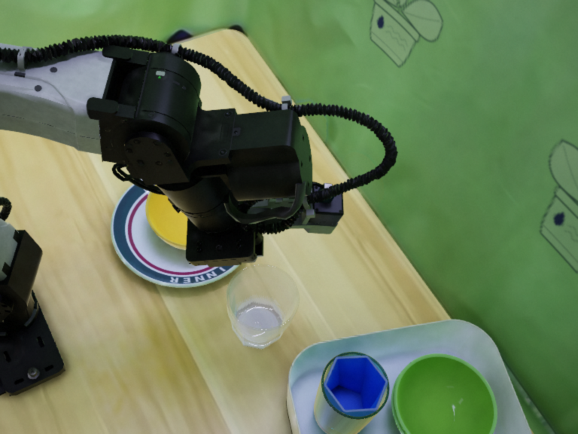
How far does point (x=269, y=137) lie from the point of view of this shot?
About 51.7 cm.
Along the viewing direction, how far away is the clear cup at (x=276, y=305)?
87.1 cm.
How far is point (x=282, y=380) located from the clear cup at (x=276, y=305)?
approx 9.2 cm
